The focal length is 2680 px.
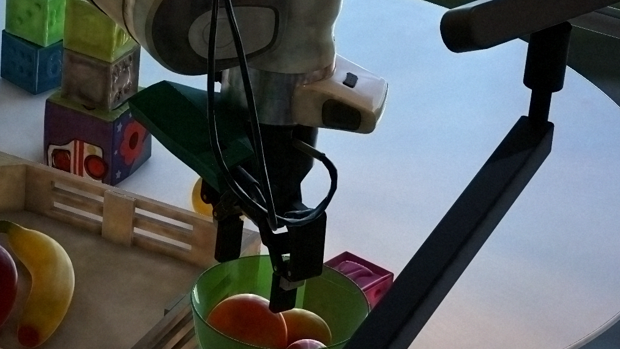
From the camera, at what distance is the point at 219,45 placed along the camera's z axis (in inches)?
79.10

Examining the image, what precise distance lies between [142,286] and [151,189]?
191mm

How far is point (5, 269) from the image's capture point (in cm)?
227.7

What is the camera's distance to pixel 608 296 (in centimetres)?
246.6

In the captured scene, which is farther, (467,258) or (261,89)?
(261,89)

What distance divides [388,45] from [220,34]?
90.4 centimetres

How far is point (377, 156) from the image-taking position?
2667 millimetres

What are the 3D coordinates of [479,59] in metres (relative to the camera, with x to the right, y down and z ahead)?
(0.182, -0.124, 2.885)

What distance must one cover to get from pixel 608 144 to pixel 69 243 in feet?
1.98

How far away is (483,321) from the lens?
2.41 m

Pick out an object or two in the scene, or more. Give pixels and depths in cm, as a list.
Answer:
- yellow banana (48, 285): 231.1 cm
- grey block (109, 85): 251.5 cm

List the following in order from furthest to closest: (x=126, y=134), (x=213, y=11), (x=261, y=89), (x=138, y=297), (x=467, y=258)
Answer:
(x=126, y=134)
(x=138, y=297)
(x=261, y=89)
(x=213, y=11)
(x=467, y=258)

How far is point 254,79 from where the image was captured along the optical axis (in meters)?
2.08

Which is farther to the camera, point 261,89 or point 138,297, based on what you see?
point 138,297

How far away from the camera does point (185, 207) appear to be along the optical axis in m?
2.54

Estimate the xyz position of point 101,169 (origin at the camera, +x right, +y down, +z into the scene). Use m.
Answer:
(-0.199, -0.005, 2.547)

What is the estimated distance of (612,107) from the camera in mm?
2811

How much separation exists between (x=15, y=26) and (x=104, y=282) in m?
0.41
